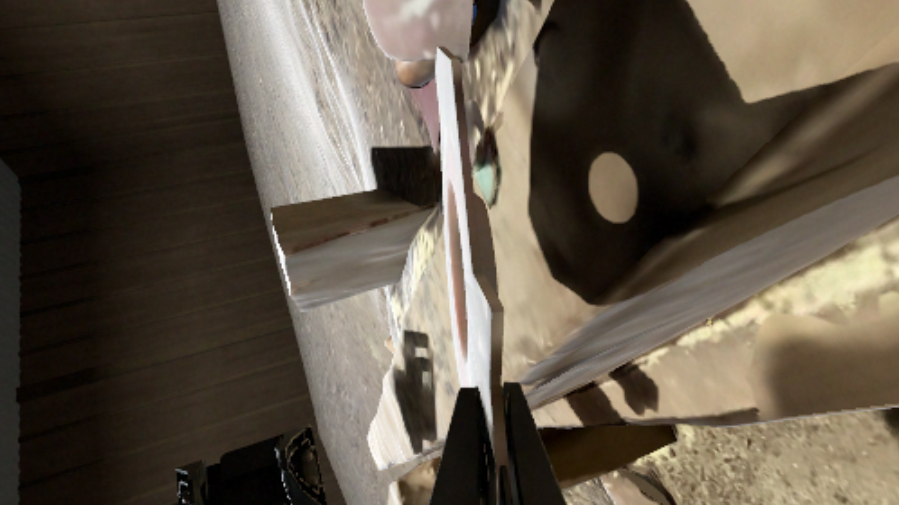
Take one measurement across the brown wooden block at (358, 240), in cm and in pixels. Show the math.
Real span ~ 10.8 cm
Edges: (350, 193), (367, 291)
Apparent span = sqrt((367 - 350)**2 + (291 - 193)**2) = 99 px
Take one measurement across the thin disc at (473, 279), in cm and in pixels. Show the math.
Real span ~ 7.5 cm
Edges: (453, 56), (487, 429)
Apparent span = sqrt((487 - 453)**2 + (429 - 56)**2) = 375 px
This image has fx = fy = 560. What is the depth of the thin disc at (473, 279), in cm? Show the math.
Depth = focal length * real span / apparent span = 560 * 7.5 / 375 = 11.2 cm
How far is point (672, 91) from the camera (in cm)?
12.8
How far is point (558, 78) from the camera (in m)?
0.171
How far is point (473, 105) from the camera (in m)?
0.219
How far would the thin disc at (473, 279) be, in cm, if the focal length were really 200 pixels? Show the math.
Depth = focal length * real span / apparent span = 200 * 7.5 / 375 = 4.0 cm
